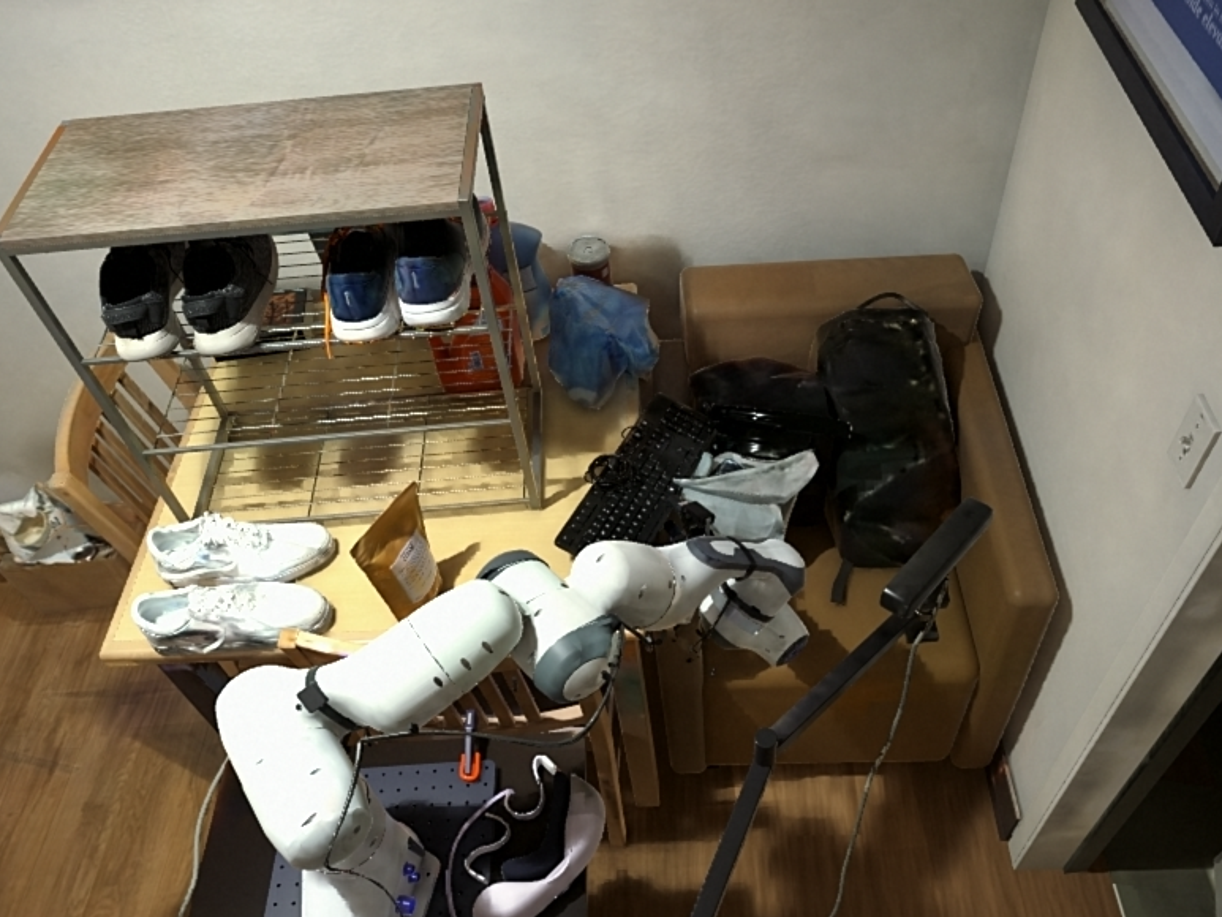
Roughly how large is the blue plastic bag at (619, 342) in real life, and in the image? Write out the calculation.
True size ≈ 21.3 cm
Edge pixels: (550, 342), (660, 342)
Size in the image = 660 − 550 = 110 px
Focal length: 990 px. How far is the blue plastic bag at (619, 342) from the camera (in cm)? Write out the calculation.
Distance = focal length × true size ÷ size in the image = 990 × 21.3 ÷ 110 = 191.7 cm
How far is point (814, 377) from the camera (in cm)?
192.9
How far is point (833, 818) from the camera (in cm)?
212.8
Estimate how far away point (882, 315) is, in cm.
185.3
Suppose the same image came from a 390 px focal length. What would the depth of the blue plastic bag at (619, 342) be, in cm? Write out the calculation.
Distance = focal length × true size ÷ size in the image = 390 × 21.3 ÷ 110 = 75.5 cm
